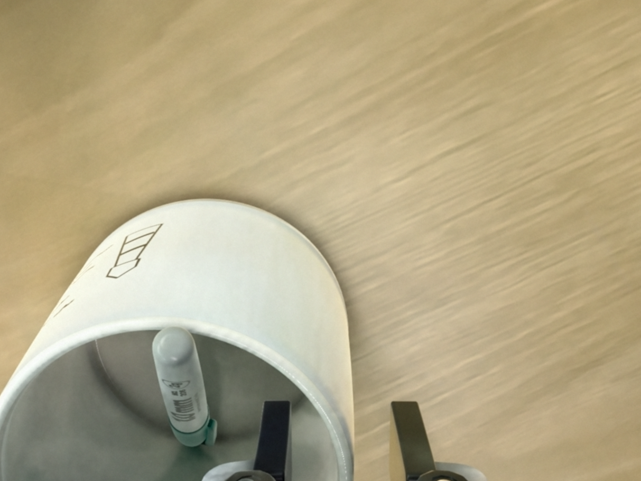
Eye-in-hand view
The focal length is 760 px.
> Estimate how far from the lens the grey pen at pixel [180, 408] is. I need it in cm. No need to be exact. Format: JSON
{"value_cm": 20}
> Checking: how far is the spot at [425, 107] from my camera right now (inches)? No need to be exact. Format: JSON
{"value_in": 10}
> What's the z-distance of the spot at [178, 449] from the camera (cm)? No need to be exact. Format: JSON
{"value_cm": 28}
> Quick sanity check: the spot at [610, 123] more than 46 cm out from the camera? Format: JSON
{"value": false}
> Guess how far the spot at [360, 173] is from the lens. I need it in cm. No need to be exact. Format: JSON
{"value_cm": 27}
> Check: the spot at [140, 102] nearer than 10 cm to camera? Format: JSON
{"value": false}
